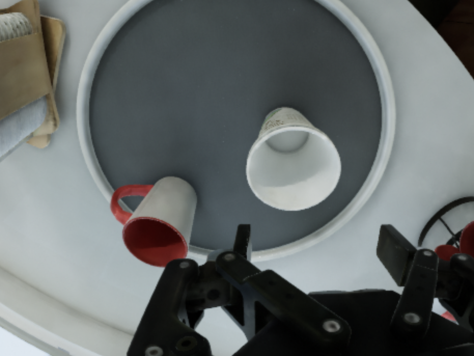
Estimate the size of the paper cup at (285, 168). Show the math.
Actual size: about 8.8 cm
Edges: (247, 168), (340, 168)
Apparent size = 340 - 247 = 93 px
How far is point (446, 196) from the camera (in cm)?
45.0
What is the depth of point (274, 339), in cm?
7.7
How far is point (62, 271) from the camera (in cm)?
58.0
